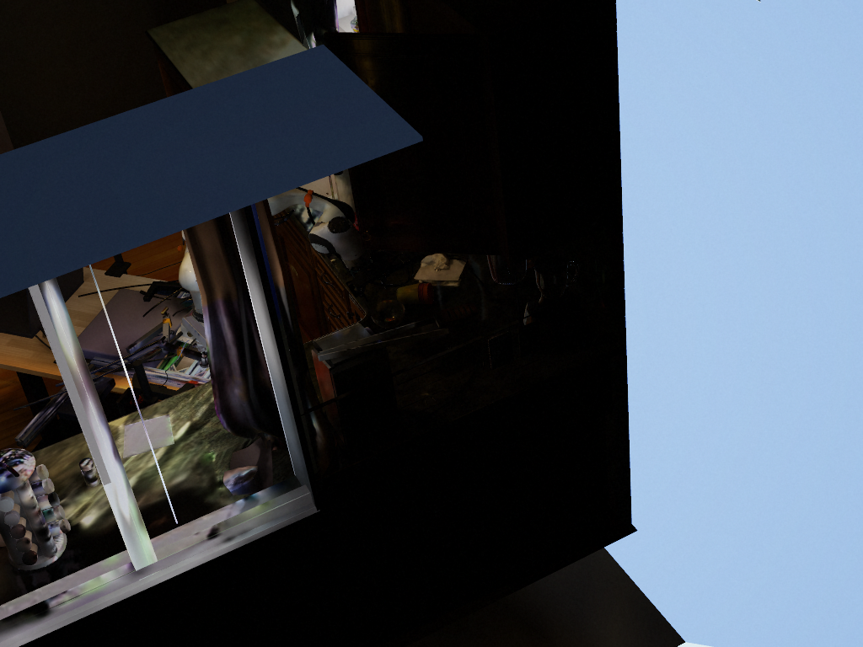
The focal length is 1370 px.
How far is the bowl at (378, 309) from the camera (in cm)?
471.4
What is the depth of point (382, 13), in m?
4.274
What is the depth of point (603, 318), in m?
4.618
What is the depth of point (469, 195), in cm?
403.1
